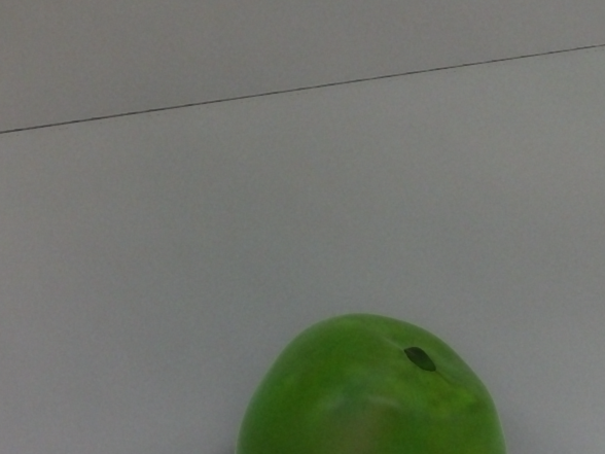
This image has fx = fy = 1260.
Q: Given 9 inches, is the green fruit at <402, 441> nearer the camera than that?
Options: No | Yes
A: No
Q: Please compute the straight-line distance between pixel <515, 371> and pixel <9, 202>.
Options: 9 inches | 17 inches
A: 9 inches
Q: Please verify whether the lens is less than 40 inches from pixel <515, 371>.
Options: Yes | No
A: Yes
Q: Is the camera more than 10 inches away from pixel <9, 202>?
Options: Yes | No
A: Yes
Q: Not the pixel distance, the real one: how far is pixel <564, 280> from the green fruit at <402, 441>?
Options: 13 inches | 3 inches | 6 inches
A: 6 inches
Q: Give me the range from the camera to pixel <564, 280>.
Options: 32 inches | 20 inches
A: 20 inches
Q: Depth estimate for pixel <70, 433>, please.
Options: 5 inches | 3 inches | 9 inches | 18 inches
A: 18 inches
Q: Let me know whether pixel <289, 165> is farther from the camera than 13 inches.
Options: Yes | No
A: Yes
